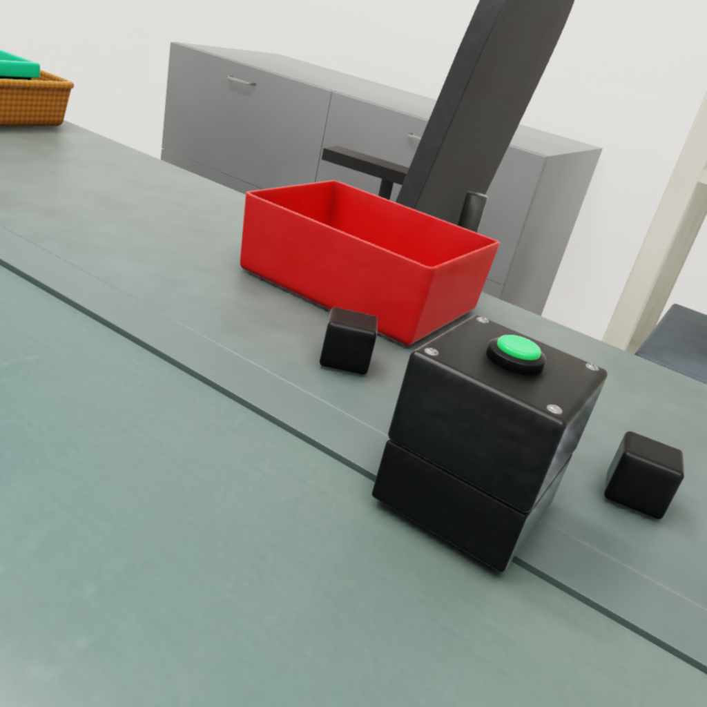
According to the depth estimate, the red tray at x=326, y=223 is 60 centimetres from the camera.
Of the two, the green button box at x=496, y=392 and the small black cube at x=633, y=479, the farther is the small black cube.
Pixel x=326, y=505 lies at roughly 31 centimetres from the camera.
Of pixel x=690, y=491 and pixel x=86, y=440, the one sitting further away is pixel x=690, y=491.
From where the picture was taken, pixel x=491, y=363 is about 28 centimetres away.
